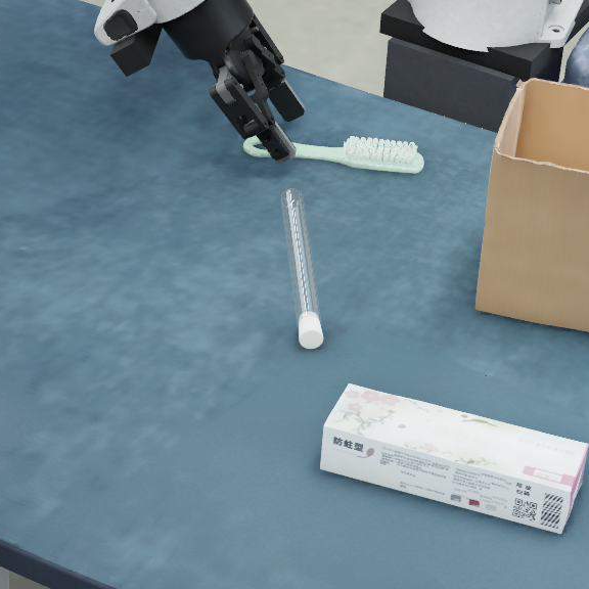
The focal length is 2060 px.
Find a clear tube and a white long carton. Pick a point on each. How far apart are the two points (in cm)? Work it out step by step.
Clear tube: at (297, 247), depth ~ 175.9 cm
White long carton: at (366, 442), depth ~ 152.8 cm
Offset in the image plane ~ 16.3 cm
Depth offset = 175.9 - 152.8 = 23.1 cm
Straight-line distance = sqrt(offset in the image plane**2 + depth offset**2) = sqrt(16.3**2 + 23.1**2) = 28.3 cm
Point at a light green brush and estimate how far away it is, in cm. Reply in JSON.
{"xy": [411, 160], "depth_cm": 190.9}
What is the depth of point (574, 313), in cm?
171.9
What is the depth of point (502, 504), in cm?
152.2
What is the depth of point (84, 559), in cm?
145.6
